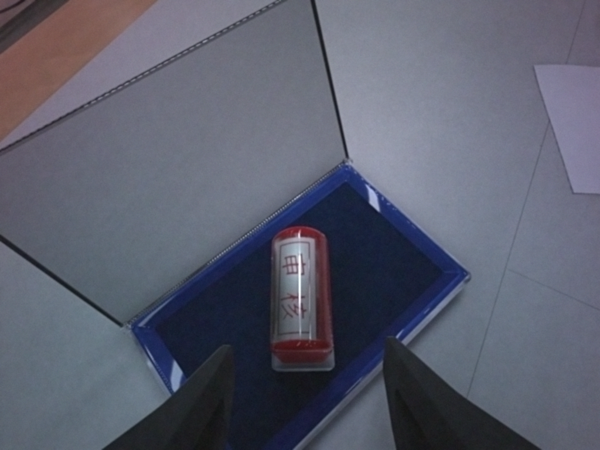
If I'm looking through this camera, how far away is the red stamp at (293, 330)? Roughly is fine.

Approx. 10 cm

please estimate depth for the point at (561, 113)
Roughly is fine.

Approx. 22 cm

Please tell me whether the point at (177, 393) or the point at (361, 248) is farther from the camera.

The point at (361, 248)

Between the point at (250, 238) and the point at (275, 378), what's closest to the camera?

The point at (275, 378)

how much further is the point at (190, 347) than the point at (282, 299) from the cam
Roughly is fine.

Approx. 4 cm

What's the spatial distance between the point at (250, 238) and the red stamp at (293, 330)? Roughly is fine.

Approx. 8 cm

